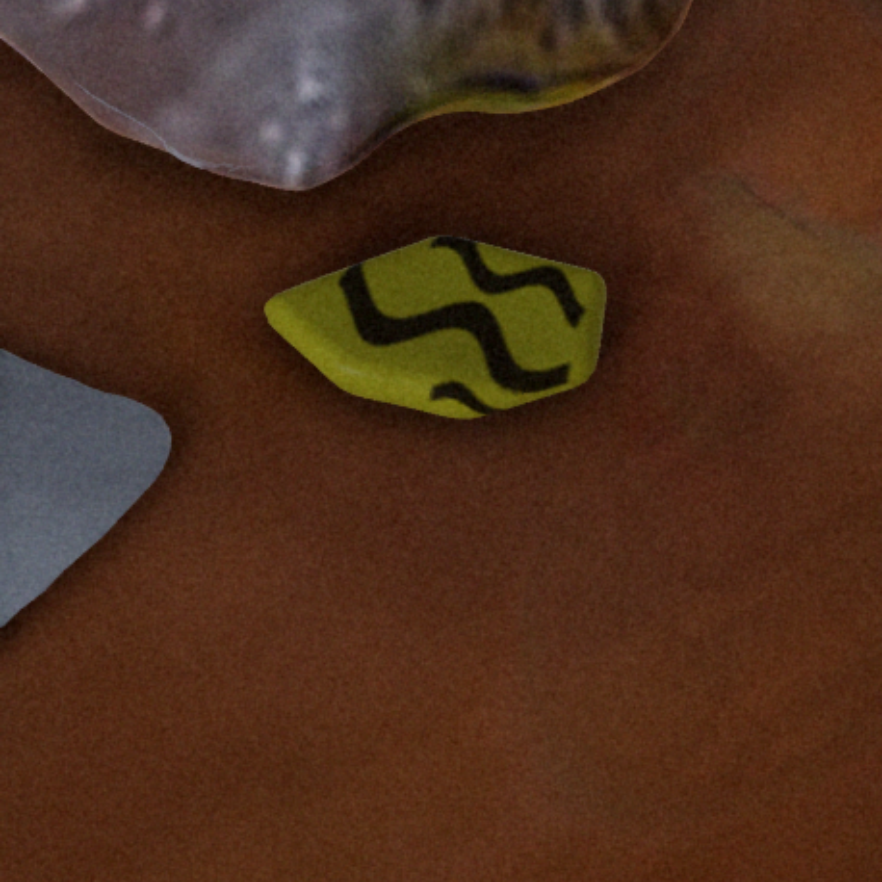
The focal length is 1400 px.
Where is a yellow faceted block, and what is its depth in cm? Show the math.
Location: (409, 326)
Endpoints: (289, 288), (596, 360)
Apparent size = √((596 − 289)² + (360 − 288)²) = 315 px
Actual size ≈ 7.0 cm
Depth = focal length × actual size ÷ apparent size = 1400 × 7.0 ÷ 315 = 31.1 cm
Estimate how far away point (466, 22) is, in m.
0.314
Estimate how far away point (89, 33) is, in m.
0.312
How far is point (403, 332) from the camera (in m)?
0.304
